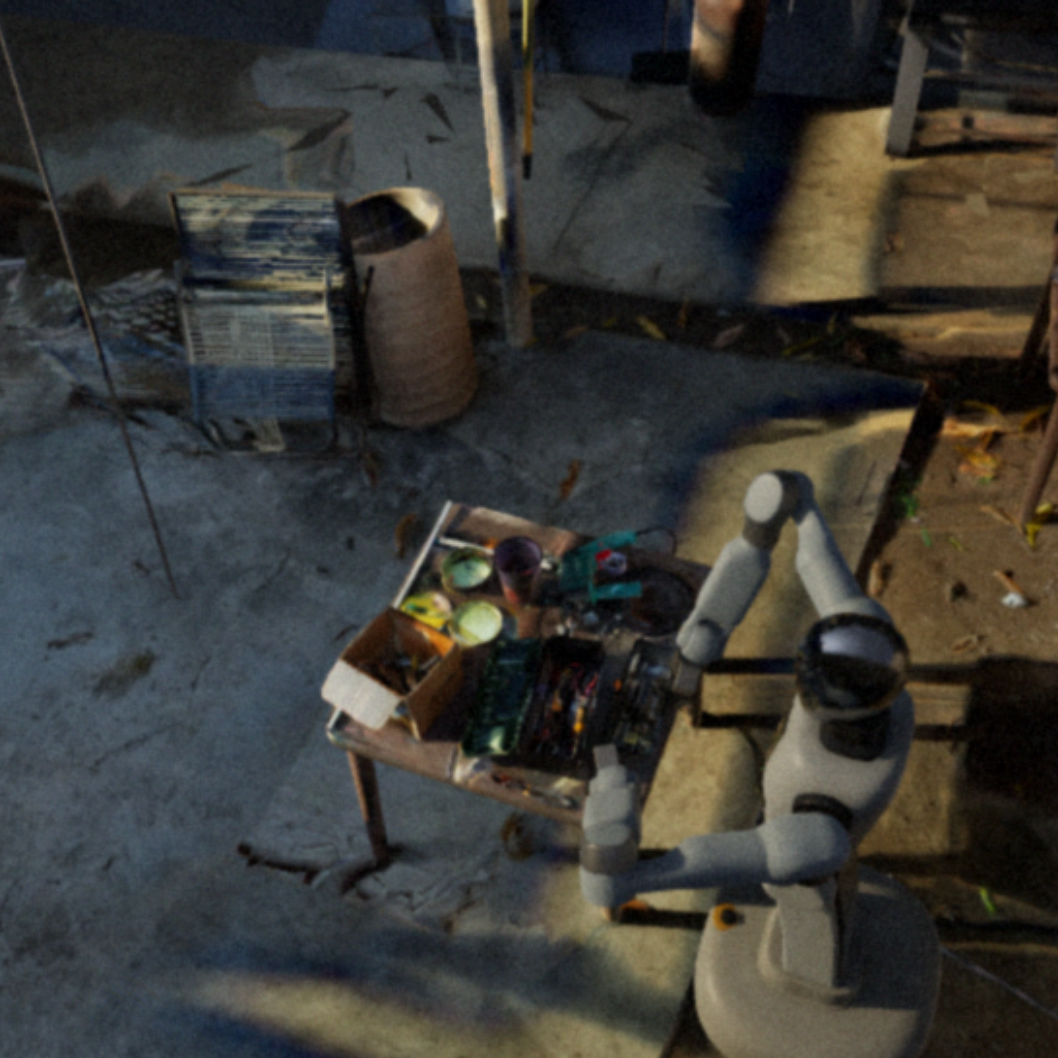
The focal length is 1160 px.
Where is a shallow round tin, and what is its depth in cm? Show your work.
Pixel: (483, 564)
Edges: (440, 570), (494, 570)
Apparent span = 494 - 440 = 54 px
True span ~ 13.8 cm
Distance from the camera = focal length * true span / apparent span = 1160 * 13.8 / 54 = 296.4 cm
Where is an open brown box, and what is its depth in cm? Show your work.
Pixel: (373, 704)
Edges: (365, 724), (433, 625)
Apparent span = sqrt((433 - 365)**2 + (724 - 625)**2) = 120 px
True span ~ 28.2 cm
Distance from the camera = focal length * true span / apparent span = 1160 * 28.2 / 120 = 272.6 cm
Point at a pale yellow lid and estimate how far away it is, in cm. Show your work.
Pixel: (487, 622)
Edges: (448, 623), (501, 623)
Apparent span = 501 - 448 = 53 px
True span ~ 13.4 cm
Distance from the camera = focal length * true span / apparent span = 1160 * 13.4 / 53 = 293.3 cm
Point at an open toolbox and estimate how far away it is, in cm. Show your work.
Pixel: (572, 663)
Edges: (478, 689), (592, 711)
Apparent span = sqrt((592 - 478)**2 + (711 - 689)**2) = 116 px
True span ~ 28.1 cm
Distance from the camera = focal length * true span / apparent span = 1160 * 28.1 / 116 = 281.0 cm
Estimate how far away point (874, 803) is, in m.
1.937
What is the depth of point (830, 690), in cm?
182.3
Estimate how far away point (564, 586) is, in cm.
285.6
